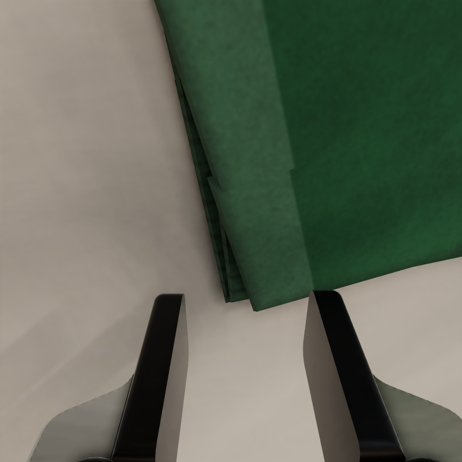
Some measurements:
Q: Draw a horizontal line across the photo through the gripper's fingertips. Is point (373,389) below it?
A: yes
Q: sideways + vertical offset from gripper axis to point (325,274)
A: 3.1 cm right / 1.9 cm down
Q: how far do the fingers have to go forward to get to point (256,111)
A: 3.9 cm
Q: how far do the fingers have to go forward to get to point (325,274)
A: 4.6 cm
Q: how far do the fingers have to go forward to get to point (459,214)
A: 5.3 cm
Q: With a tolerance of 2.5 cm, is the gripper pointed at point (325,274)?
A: no
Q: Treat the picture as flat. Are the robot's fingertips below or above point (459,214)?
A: below
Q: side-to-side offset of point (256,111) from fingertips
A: 0.3 cm right
